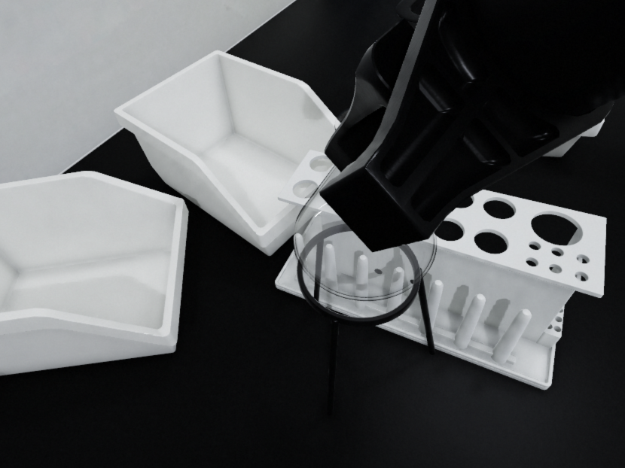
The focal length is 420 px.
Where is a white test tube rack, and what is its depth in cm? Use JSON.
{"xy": [504, 310], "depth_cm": 32.9}
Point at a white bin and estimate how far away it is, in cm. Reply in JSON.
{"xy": [75, 247], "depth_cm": 44.7}
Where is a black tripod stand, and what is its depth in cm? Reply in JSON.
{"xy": [391, 317], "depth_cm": 24.7}
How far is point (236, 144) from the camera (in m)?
0.573
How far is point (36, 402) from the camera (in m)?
0.365
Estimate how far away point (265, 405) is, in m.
0.339
